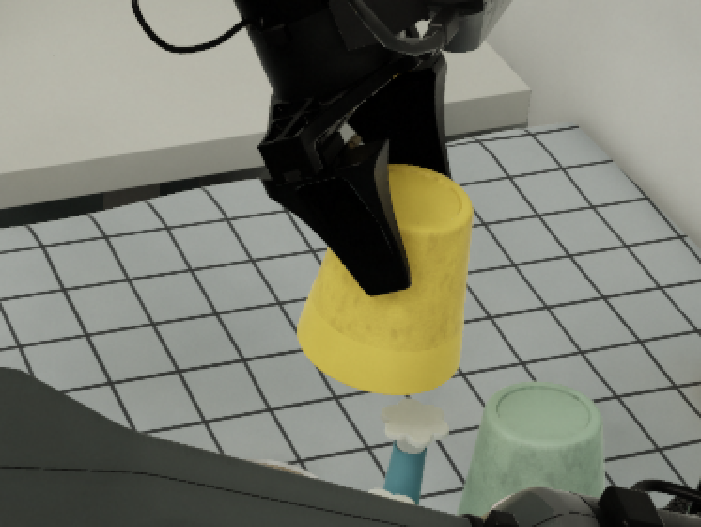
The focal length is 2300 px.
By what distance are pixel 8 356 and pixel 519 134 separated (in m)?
0.42

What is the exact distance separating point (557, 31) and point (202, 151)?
258mm

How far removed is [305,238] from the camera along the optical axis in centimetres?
142.9

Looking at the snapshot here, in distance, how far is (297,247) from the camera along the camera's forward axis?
55.91 inches

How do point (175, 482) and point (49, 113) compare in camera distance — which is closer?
point (175, 482)

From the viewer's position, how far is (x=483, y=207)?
4.835ft

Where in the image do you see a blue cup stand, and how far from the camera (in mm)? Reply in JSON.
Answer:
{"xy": [410, 452], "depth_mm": 1067}

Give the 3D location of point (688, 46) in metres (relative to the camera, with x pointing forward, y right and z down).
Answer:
(1.430, 0.210, -0.135)

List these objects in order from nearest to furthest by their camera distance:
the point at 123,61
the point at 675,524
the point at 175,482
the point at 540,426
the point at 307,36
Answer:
the point at 175,482
the point at 675,524
the point at 307,36
the point at 540,426
the point at 123,61

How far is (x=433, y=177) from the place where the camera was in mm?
1032

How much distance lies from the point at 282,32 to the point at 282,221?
1.614ft

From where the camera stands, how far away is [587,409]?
107.2 centimetres

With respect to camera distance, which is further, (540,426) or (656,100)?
(656,100)

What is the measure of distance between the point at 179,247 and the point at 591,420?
417mm

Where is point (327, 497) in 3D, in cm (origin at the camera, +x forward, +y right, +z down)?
(54.8, -0.5, 5.6)

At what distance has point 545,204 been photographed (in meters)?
1.48

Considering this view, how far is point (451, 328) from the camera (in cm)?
103.0

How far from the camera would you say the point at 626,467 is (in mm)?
1264
